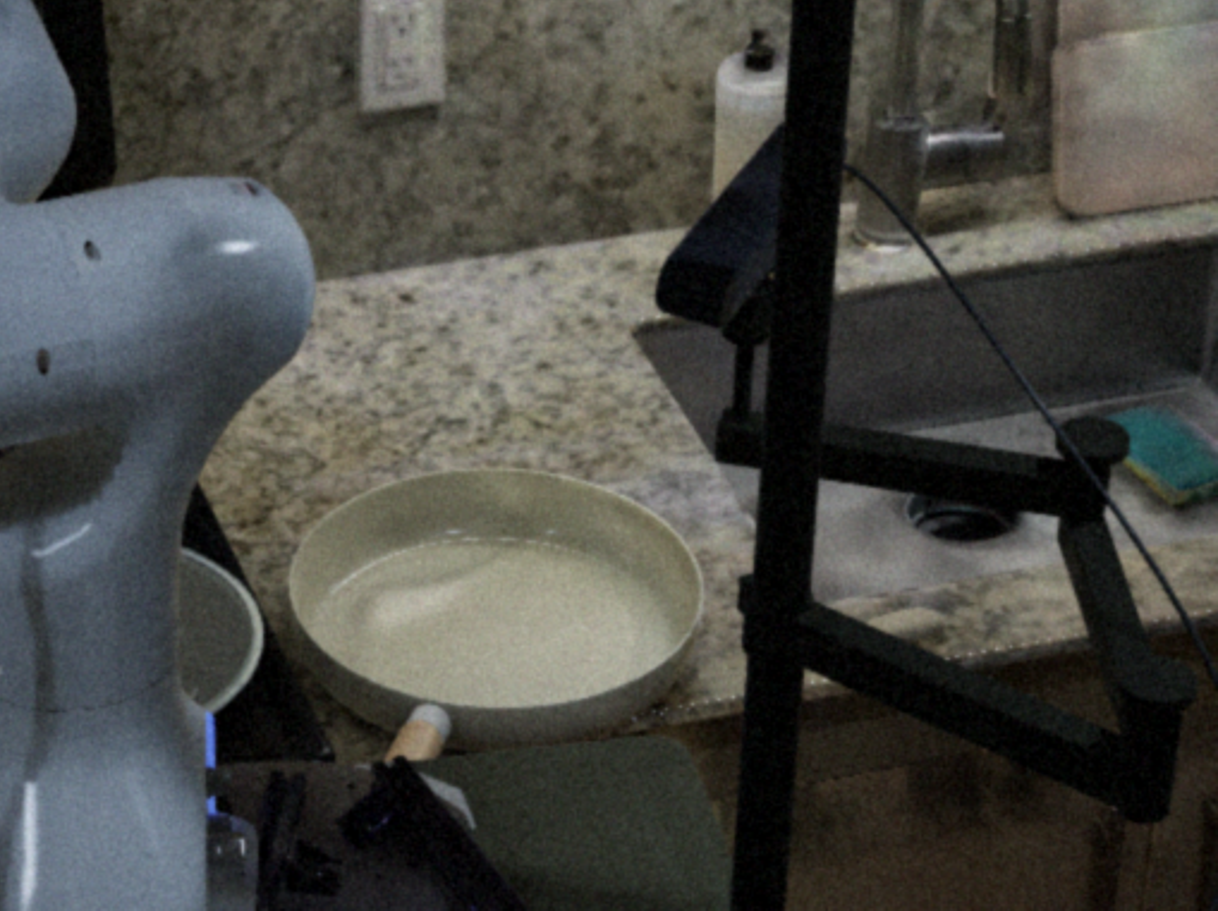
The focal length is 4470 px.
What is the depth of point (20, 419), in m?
2.088
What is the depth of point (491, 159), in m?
3.507
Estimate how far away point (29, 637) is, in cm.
216.6
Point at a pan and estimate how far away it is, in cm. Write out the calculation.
Position in the image: (541, 575)
Endpoints: (294, 629), (703, 587)
Apparent span = √((703 - 294)² + (629 - 587)²) = 411 px
True span ≈ 28.6 cm
Depth = focal length × true span / apparent span = 4470 × 28.6 / 411 = 311.1 cm
